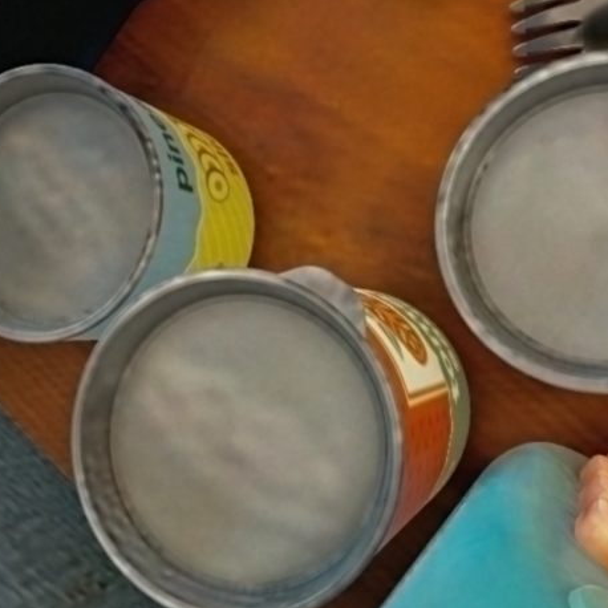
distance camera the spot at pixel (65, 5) 0.238 m
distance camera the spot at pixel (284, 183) 0.243 m
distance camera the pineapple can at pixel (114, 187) 0.205 m
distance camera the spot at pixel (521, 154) 0.173 m
